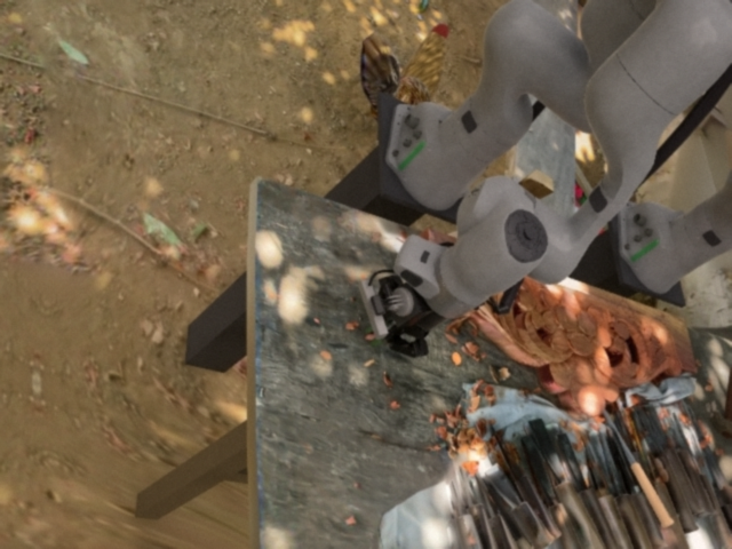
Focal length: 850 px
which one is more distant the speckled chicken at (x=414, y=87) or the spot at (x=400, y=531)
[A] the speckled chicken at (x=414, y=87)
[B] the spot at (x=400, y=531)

[A] the speckled chicken at (x=414, y=87)

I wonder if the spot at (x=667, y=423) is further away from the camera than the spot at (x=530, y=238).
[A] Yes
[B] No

[A] Yes

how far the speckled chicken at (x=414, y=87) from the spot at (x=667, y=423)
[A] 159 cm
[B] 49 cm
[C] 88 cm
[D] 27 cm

[A] 159 cm

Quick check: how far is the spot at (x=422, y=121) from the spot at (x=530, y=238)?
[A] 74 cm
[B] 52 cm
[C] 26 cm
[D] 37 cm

[B] 52 cm

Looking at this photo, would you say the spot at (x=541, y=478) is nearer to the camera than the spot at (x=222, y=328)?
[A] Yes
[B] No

[A] Yes

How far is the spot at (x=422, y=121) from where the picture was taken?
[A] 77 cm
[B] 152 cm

[B] 152 cm

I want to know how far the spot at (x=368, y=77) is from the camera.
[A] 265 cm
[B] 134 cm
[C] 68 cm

[A] 265 cm

